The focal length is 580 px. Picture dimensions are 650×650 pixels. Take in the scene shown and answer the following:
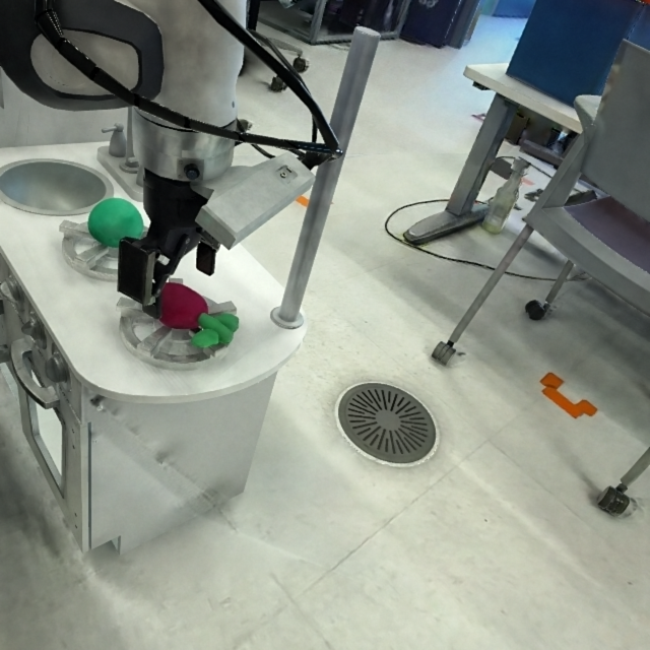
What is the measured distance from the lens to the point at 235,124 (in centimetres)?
49.6

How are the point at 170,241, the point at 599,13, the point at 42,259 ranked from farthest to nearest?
the point at 599,13 → the point at 42,259 → the point at 170,241

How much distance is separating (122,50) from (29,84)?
6.9 cm

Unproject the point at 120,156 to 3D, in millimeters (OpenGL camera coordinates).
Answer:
(-332, 273, -939)

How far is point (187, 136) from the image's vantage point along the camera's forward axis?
0.467 metres

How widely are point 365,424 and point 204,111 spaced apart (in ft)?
2.981

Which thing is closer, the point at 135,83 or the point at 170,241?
the point at 135,83

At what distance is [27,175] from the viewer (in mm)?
890

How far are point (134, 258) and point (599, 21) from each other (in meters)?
1.425

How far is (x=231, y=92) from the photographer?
1.548 ft

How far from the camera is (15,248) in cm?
72.9

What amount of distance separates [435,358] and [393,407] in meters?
0.237

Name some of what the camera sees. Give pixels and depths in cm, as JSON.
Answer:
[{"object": "pink plush beet", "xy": [184, 314], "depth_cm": 63.8}, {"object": "green toy", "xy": [124, 218], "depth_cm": 72.2}, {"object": "tap knob", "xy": [115, 150], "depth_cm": 93.1}, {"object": "toy sink bowl", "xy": [67, 198], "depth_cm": 92.2}, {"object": "toy oven door", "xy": [63, 431], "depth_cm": 72.8}, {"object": "bottle", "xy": [496, 209], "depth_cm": 213.4}]

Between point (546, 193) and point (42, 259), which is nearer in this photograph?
point (42, 259)

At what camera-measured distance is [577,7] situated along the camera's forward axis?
1.463 metres

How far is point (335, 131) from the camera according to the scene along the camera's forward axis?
1.931 feet

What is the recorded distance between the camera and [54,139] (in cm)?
94.4

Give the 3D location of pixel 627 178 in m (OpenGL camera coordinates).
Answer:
(0.579, 0.281, -1.109)
